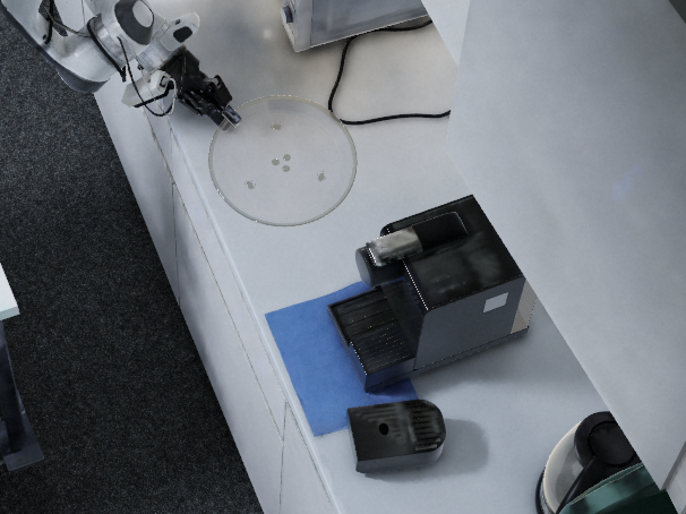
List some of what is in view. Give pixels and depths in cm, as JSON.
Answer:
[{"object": "cabinet door", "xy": [672, 161], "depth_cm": 195.3}, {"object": "black coffee machine", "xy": [404, 330], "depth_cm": 306.8}, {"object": "glass turntable", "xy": [297, 164], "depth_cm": 331.0}]

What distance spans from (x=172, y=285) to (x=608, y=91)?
211.5 cm

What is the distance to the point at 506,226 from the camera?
8.150ft

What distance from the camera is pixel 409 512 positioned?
300.3cm

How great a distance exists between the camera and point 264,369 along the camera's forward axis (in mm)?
3255

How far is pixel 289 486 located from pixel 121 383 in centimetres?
80.9

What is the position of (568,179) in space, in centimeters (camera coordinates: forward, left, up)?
(222.7, -27.6, 9.5)

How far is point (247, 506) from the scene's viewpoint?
395.1cm

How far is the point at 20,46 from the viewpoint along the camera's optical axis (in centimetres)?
451.2

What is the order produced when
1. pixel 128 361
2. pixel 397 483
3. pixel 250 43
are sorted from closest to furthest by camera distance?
1. pixel 397 483
2. pixel 250 43
3. pixel 128 361

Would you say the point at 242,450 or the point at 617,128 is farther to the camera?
the point at 242,450

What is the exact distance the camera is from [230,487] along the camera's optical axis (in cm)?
397.1

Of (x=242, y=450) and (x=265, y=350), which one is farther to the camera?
(x=242, y=450)

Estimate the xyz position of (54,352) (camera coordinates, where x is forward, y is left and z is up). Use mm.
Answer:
(4108, 645, -214)

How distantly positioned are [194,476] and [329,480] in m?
1.008

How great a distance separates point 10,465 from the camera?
3885mm

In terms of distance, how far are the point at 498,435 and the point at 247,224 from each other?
58.8 centimetres

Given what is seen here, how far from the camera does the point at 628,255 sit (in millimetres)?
2152
